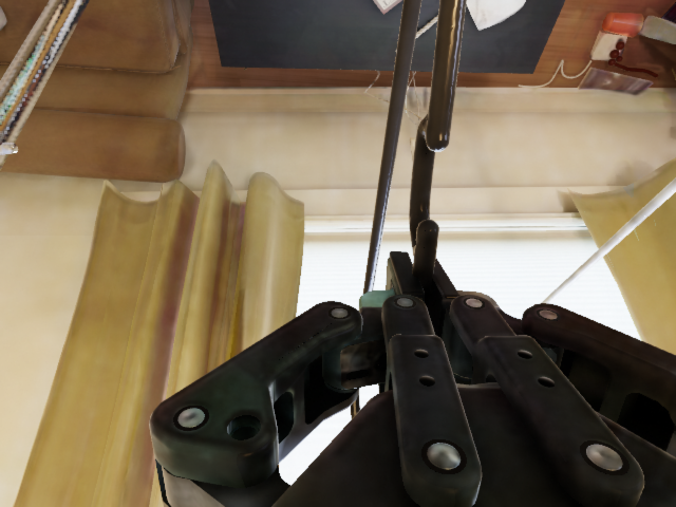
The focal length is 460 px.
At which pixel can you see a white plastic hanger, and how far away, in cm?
(663, 195), 31.9 cm

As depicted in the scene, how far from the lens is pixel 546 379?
9.1cm

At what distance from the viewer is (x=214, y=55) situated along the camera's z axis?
1.789 metres

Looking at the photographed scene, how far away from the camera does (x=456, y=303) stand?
5.01 inches

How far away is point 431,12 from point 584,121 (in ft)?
3.178

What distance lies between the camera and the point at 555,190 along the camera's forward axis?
5.002 feet

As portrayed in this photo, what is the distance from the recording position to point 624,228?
35.3 cm

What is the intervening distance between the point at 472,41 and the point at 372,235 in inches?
47.24

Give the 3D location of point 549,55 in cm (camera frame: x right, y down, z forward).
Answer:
(82.7, -77.3, 180.6)

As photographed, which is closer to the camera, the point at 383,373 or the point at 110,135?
the point at 383,373

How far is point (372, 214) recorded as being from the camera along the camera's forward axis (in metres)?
1.411

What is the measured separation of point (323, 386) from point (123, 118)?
1.358 metres

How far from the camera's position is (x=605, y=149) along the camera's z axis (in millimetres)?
1732

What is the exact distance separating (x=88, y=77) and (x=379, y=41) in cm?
83.7

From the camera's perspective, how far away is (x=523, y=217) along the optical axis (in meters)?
1.411

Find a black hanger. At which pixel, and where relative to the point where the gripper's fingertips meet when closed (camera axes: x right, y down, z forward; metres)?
[425, 151], offset (0.001, -0.040, -0.028)

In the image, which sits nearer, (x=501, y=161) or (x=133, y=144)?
(x=133, y=144)

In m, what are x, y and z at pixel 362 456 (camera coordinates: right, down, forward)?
(0.004, 0.035, 0.080)
